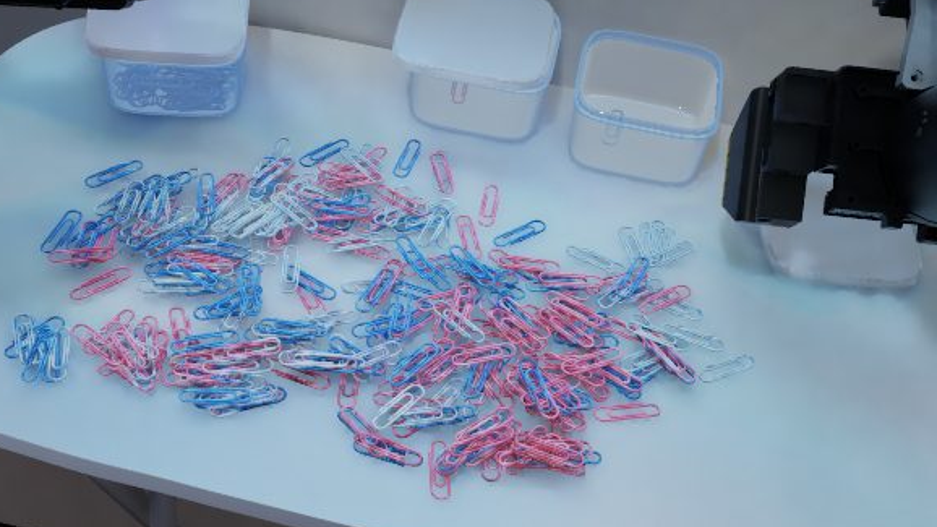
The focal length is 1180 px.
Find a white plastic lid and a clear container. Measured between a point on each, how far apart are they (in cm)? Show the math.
White plastic lid: pixel (477, 52), depth ≈ 60.7 cm
Clear container: pixel (676, 117), depth ≈ 66.0 cm
Offset across the image ≈ 11.5 cm
Depth offset = 66.0 - 60.7 = 5.3 cm
Total distance = sqrt(offset across the image^2 + depth offset^2) = sqrt(11.5^2 + 5.3^2) = 12.7 cm
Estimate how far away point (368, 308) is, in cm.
54.6
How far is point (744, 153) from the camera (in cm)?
53.5
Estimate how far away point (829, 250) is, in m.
0.600
